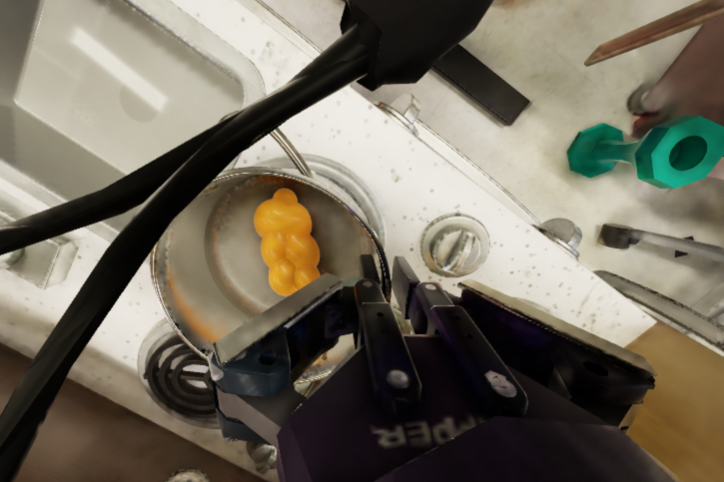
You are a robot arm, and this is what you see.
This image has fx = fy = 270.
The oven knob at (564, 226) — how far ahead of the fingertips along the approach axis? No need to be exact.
3 inches.
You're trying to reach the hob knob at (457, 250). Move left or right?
Right.
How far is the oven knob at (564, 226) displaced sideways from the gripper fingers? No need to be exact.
7 inches right.
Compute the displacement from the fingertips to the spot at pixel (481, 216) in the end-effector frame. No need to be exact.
3 inches right; 1 inch up; 2 inches forward.
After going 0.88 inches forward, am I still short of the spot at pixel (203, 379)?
Yes.
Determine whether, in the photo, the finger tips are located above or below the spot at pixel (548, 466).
In the photo, the finger tips are above the spot at pixel (548, 466).
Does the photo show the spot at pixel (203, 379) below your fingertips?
Yes.
